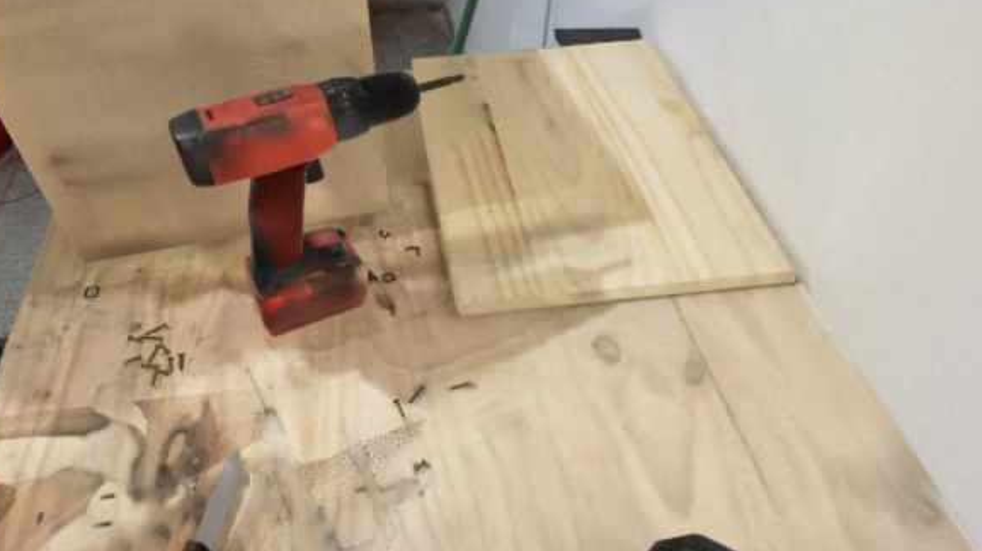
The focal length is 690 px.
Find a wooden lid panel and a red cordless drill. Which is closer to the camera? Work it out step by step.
Wooden lid panel: at (567, 187), depth ≈ 77.7 cm
Red cordless drill: at (245, 136), depth ≈ 51.5 cm
Depths: 51.5 < 77.7
Answer: red cordless drill
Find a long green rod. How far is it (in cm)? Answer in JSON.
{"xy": [467, 9], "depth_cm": 141.6}
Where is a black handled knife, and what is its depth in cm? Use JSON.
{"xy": [216, 509], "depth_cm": 54.9}
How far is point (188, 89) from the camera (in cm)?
63.3
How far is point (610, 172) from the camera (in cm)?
79.2
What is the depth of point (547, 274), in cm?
69.0
